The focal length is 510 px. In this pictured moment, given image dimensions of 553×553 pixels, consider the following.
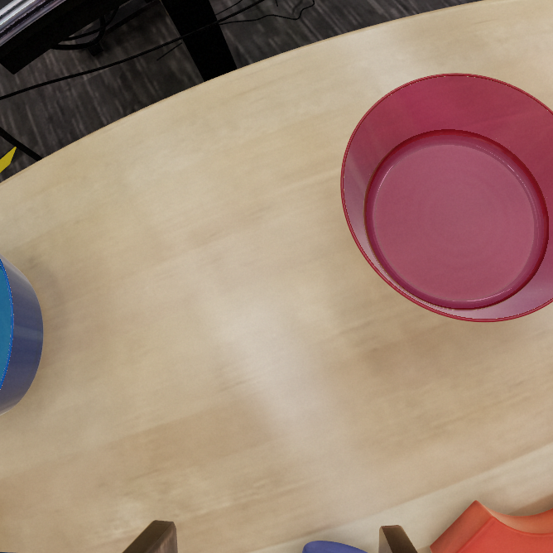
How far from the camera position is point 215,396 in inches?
9.99

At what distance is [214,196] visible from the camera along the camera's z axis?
27.6 cm

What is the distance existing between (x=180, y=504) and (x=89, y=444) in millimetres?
61

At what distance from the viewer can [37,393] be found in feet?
0.886

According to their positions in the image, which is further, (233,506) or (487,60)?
(487,60)

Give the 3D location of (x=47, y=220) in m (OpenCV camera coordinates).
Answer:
(-0.140, -0.037, 0.291)

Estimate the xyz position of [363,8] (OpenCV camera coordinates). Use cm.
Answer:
(24.8, -81.3, 138.2)

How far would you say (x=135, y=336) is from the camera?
267mm

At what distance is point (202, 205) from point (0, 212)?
14.1 cm

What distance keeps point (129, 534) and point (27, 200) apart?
0.210 m

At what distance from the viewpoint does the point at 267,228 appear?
0.879 ft

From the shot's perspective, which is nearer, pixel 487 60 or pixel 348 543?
pixel 348 543

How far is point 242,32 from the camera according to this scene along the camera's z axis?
4.661 ft

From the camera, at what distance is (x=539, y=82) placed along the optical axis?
0.263 m

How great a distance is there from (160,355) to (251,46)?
4.428 feet

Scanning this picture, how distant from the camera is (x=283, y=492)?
0.784 feet

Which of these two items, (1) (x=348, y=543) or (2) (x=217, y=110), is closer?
(1) (x=348, y=543)
